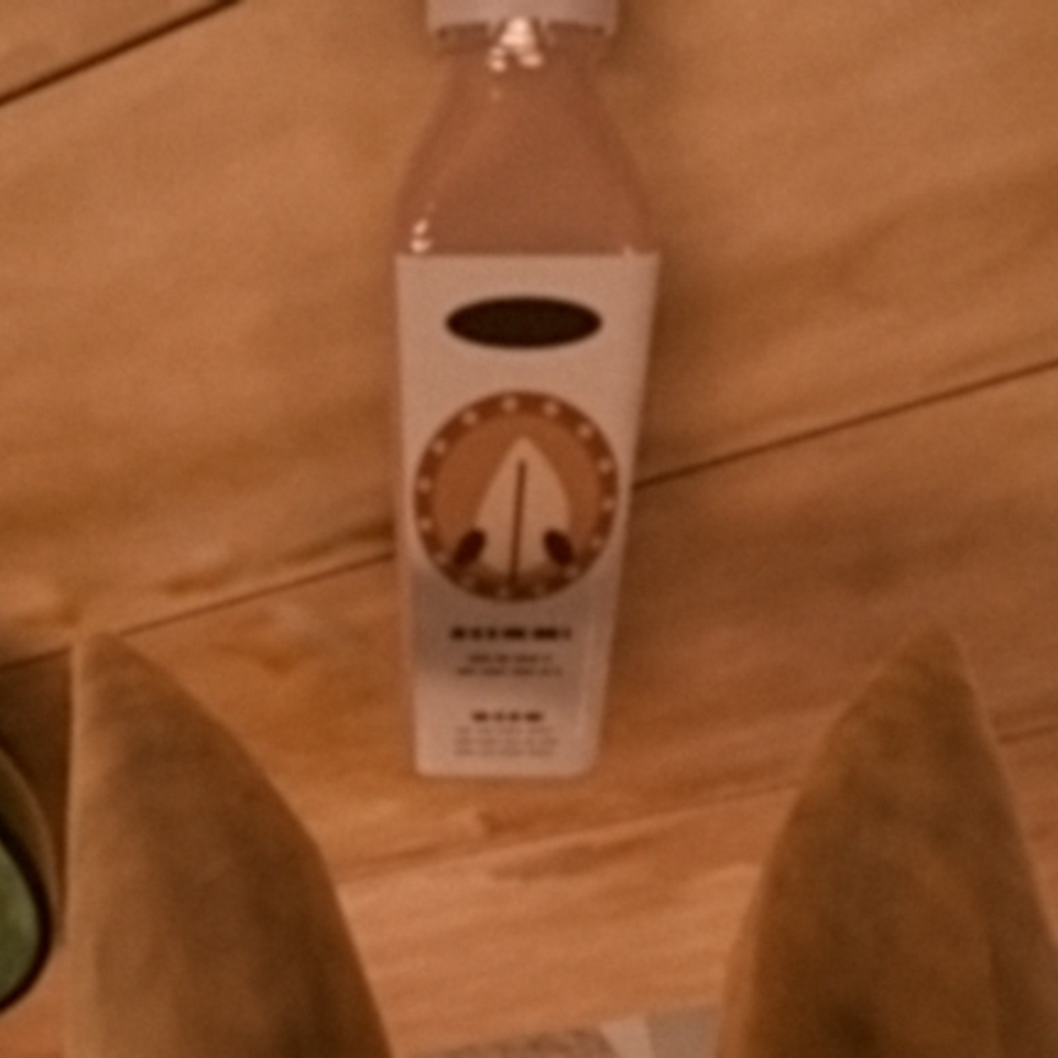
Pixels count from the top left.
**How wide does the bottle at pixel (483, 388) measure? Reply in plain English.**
A gripper closing on the bottle at pixel (483, 388) needs an opening of about 5.4 cm.

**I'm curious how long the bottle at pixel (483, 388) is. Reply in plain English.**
Along its longest axis, the bottle at pixel (483, 388) measures 17.8 cm.

